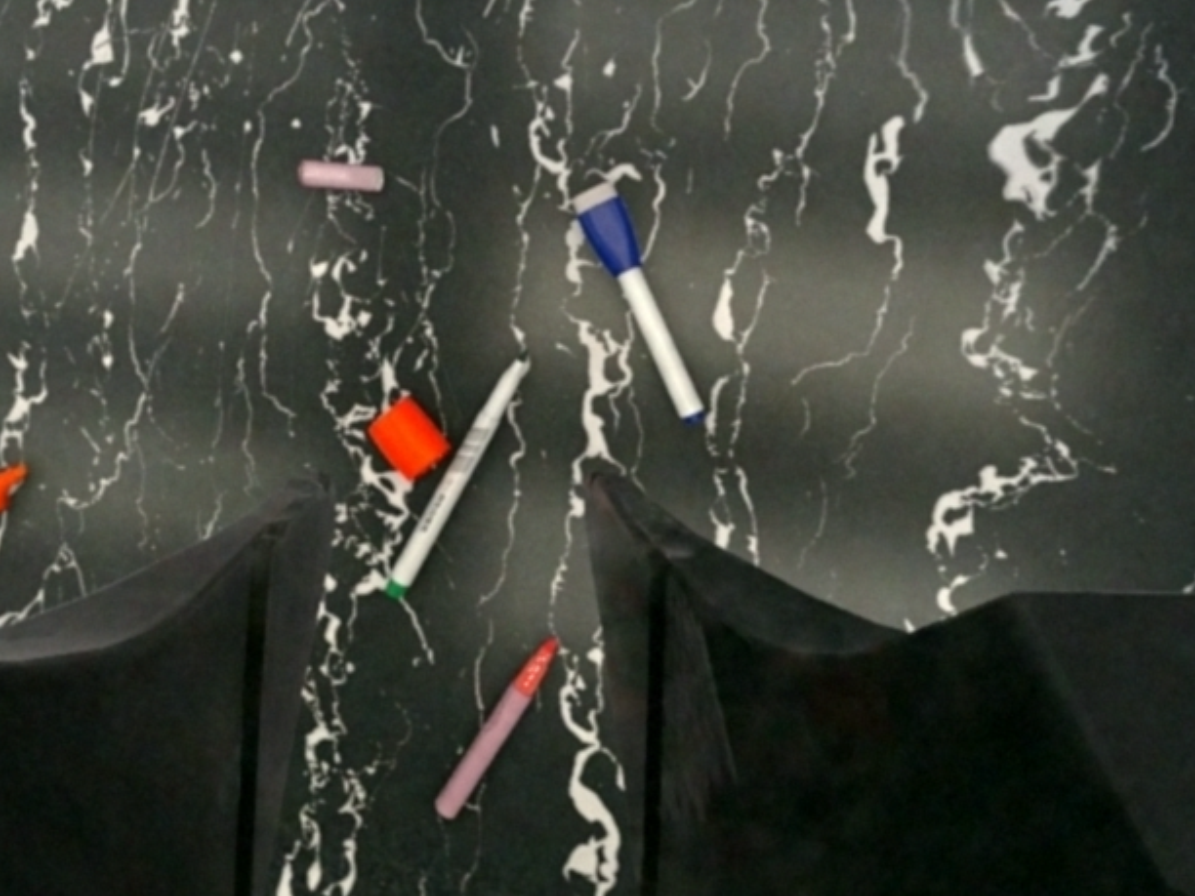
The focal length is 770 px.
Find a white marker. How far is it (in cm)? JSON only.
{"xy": [635, 293], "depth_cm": 34.0}
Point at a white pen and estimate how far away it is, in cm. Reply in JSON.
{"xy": [444, 506], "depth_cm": 36.4}
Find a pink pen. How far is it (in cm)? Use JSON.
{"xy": [469, 773], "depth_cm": 36.2}
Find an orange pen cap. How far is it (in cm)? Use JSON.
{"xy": [424, 442], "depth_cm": 35.9}
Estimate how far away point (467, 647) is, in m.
0.37
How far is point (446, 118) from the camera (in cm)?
36.9
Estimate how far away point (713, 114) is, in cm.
34.1
